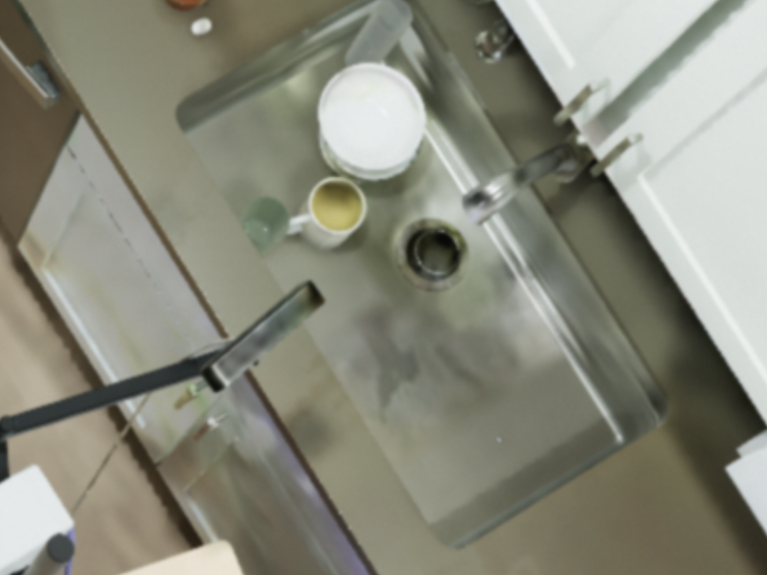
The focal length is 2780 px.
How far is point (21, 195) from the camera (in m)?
4.33
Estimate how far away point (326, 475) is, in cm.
368.8
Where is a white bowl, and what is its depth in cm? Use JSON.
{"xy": [383, 120], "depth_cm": 391.1}
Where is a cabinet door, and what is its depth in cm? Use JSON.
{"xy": [82, 244], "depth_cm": 417.4}
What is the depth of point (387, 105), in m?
3.91
